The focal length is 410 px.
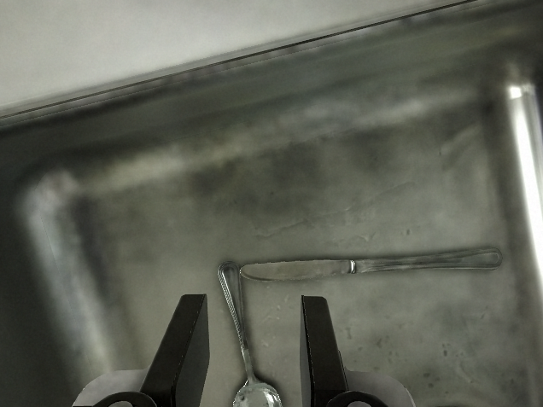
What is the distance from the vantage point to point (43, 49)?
0.609ft

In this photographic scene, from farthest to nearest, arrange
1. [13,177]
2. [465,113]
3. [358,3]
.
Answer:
[465,113] > [13,177] > [358,3]

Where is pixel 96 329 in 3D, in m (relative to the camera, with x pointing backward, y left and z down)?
(-0.331, 0.142, 0.102)

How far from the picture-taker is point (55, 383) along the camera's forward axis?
0.971 feet

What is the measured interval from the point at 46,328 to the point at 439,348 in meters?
0.32

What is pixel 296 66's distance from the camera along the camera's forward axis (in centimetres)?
22.0

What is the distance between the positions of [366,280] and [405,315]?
0.05 meters

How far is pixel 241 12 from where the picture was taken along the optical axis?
18.6 centimetres

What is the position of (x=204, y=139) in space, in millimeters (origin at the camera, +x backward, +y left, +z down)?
(-316, 52, -49)

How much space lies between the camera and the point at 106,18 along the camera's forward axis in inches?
7.27

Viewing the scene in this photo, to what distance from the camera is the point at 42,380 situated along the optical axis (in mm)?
284

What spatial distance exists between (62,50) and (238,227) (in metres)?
0.19

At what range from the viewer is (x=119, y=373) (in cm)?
8.2

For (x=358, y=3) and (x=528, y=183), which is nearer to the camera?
(x=358, y=3)

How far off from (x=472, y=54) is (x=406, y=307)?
0.21 metres

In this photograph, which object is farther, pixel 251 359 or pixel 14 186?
pixel 251 359

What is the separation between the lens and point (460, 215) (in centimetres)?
34.3
